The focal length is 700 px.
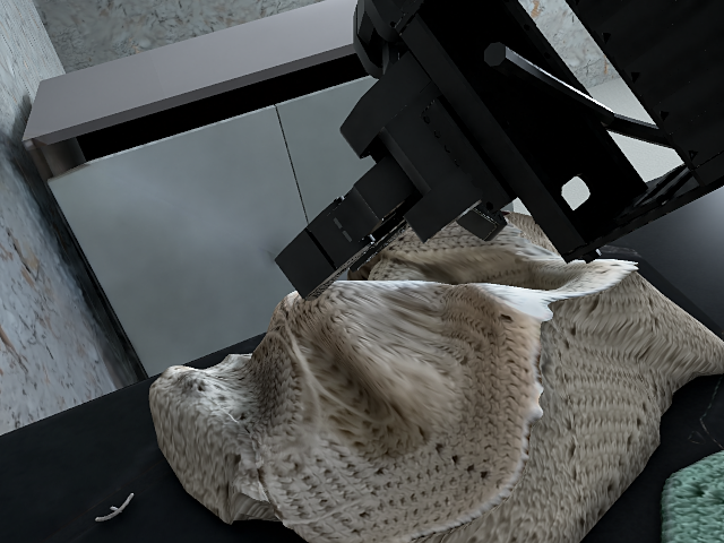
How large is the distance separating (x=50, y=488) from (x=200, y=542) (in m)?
0.140

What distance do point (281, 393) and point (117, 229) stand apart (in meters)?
0.938

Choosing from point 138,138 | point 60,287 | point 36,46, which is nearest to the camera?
point 60,287

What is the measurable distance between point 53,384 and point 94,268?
364 millimetres

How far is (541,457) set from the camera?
362mm

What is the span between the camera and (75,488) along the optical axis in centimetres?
49.1

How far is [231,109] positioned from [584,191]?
3.801 ft

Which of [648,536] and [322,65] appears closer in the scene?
[648,536]

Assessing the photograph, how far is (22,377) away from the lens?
2.772 feet

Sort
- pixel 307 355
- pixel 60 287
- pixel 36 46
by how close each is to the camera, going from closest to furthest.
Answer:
pixel 307 355, pixel 60 287, pixel 36 46

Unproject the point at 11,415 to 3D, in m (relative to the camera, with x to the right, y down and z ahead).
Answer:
(-0.385, 0.159, 0.773)

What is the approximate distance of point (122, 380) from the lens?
1400mm

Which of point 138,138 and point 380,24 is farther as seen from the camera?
point 138,138

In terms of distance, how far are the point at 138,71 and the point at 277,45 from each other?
0.972ft

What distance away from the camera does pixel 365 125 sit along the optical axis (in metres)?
0.253

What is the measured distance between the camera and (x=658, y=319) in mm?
421

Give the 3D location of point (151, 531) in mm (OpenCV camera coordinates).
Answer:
(-133, 164, 444)

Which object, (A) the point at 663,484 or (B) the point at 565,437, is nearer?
(B) the point at 565,437

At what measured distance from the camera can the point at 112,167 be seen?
1.211 metres

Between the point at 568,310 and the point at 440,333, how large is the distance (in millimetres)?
74

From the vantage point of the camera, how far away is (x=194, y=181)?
1.268 metres

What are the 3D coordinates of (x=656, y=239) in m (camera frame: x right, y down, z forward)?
(0.253, -0.028, 0.604)

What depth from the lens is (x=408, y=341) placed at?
40.5 centimetres
